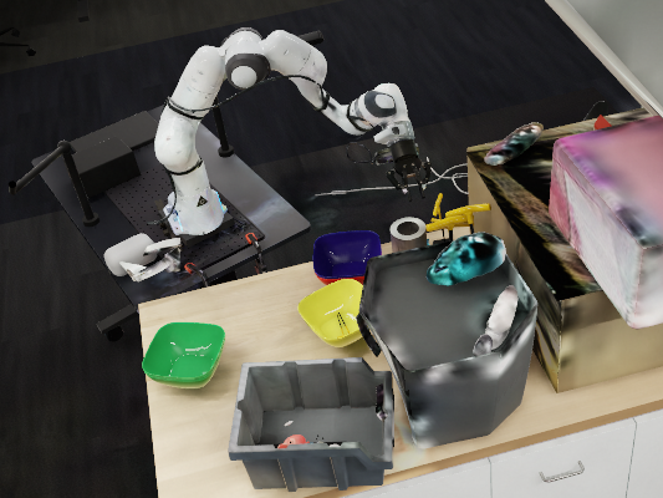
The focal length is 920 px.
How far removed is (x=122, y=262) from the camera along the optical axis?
2.787m

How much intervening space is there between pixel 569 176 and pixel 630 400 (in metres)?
0.585

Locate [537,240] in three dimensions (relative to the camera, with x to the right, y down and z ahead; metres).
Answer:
(0.498, -0.020, 2.206)

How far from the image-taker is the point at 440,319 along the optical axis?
2137mm

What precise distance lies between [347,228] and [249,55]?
1882 millimetres

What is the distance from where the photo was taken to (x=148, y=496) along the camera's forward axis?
3239 millimetres

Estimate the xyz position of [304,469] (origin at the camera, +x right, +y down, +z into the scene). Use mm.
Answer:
(-62, 500, 2075)

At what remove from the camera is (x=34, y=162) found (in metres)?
3.411

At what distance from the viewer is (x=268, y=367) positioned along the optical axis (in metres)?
2.207

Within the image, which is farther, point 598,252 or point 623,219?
point 598,252

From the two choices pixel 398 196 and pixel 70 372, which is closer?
pixel 70 372

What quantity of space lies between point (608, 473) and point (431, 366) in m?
0.666

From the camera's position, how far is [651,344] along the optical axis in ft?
7.247

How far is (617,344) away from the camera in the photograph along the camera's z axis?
2.182 meters

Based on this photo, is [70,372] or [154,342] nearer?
[154,342]

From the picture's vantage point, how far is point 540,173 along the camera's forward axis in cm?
241.1

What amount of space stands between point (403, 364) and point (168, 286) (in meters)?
0.981
